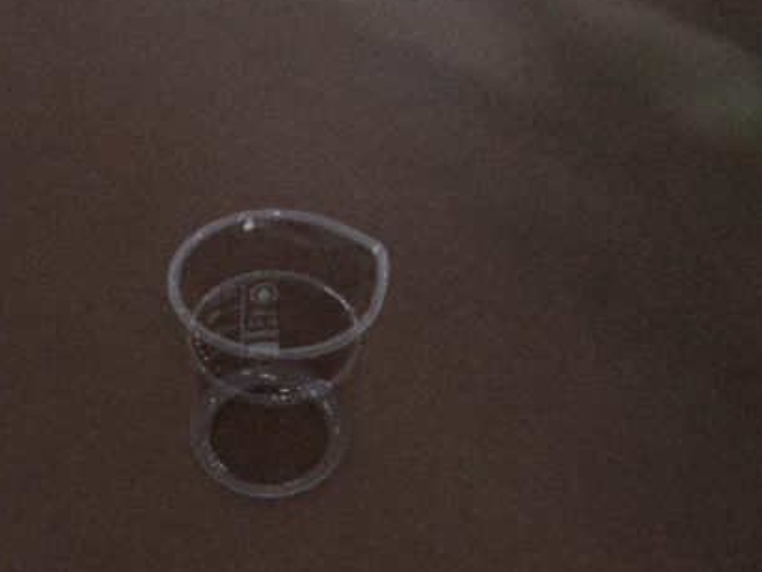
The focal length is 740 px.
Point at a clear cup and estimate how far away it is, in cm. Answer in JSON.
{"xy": [299, 375], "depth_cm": 15.8}
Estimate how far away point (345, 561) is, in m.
0.180
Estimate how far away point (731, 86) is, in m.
0.404
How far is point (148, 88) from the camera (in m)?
0.347
